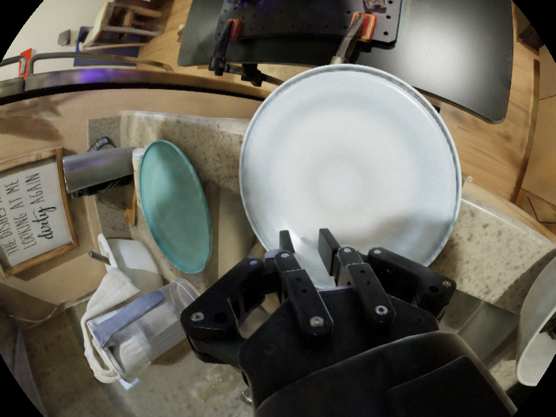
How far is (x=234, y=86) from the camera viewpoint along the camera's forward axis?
0.874 m

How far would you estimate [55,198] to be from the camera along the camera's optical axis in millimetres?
370

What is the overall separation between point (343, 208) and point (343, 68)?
0.132m

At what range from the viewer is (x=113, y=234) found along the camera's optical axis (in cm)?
57.1

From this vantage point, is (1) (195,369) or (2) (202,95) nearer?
(1) (195,369)

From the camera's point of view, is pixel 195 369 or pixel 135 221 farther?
pixel 135 221

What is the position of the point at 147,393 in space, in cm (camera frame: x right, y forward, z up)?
(-33.9, 33.9, -48.0)

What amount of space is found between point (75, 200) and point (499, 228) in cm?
86.9

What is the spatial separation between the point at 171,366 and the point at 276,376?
2.042 ft

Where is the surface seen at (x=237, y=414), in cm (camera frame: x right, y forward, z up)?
(-10.2, 35.7, -51.3)

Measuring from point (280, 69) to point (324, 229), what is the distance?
4.136ft

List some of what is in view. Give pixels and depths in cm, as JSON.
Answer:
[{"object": "steel tumbler", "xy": [90, 172], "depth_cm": 33.3}, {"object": "teal plate", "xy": [174, 222], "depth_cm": 40.1}, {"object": "water filter pitcher", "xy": [152, 329], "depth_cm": 32.3}]

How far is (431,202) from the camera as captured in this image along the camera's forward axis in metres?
0.148

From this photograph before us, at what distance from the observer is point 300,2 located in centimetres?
20.4

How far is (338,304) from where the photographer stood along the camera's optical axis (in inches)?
3.30

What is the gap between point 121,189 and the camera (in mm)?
559

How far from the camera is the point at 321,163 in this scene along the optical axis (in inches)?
8.07

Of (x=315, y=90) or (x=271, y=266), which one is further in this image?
(x=315, y=90)
